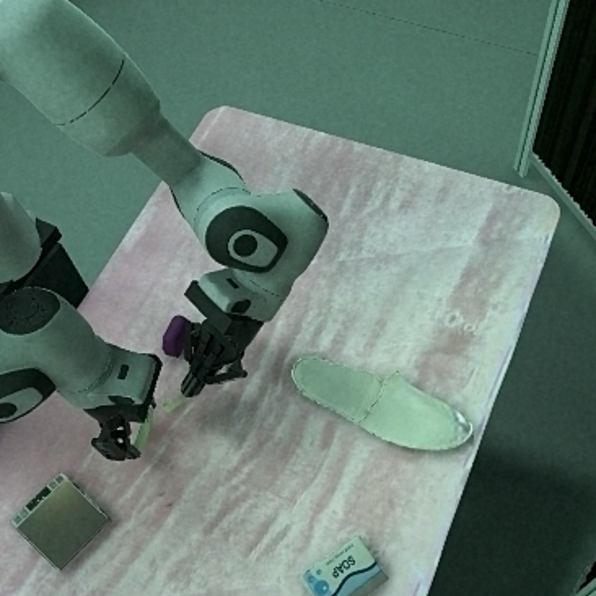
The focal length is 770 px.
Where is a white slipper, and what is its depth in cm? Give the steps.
Pixel: (427, 417)
Opposite edges: (303, 358), (461, 444)
Size in pixels = sqrt((461 - 303)**2 + (444 - 358)**2) = 180 px
Physical size ~ 28.2 cm
Depth = focal length * physical size / size in pixels = 770 * 28.2 / 180 = 120.6 cm
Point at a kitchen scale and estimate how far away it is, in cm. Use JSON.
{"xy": [59, 513], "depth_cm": 112.3}
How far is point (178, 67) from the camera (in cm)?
264.4
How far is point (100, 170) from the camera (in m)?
2.445
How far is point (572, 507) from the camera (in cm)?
186.3
